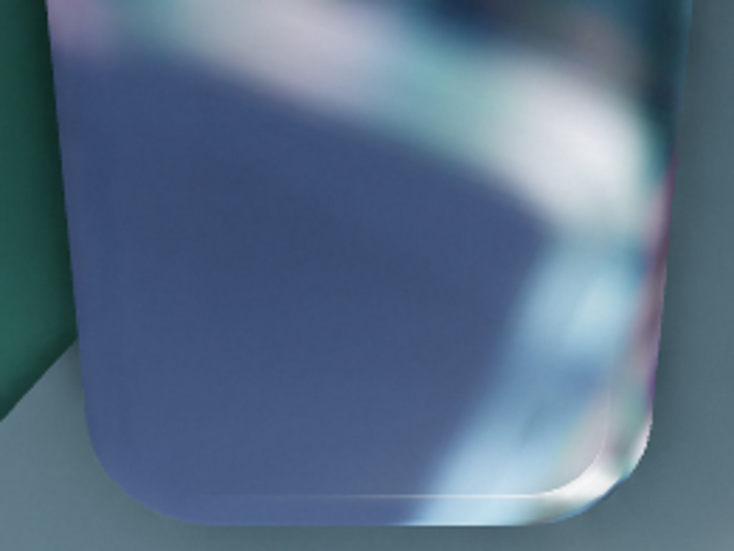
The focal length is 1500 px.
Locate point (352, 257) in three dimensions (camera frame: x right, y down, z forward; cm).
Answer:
(-0.1, -0.1, 9.4)

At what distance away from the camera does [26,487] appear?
0.105 meters

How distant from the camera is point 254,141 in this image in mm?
91

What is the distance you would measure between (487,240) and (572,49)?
0.013m

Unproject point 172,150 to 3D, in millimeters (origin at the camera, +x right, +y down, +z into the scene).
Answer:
(-12, -8, 91)

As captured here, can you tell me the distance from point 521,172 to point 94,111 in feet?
0.086

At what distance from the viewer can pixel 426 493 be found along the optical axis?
0.334 ft

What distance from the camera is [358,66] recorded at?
89 millimetres

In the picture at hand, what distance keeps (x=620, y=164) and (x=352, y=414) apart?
2.4 cm

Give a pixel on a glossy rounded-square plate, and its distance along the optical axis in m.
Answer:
(355, 198), 0.093 m

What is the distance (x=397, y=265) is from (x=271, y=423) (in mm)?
14

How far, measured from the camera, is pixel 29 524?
106 mm

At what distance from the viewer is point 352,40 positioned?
8.8 centimetres

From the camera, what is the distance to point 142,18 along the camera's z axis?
0.288 feet

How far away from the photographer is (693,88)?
0.092 meters
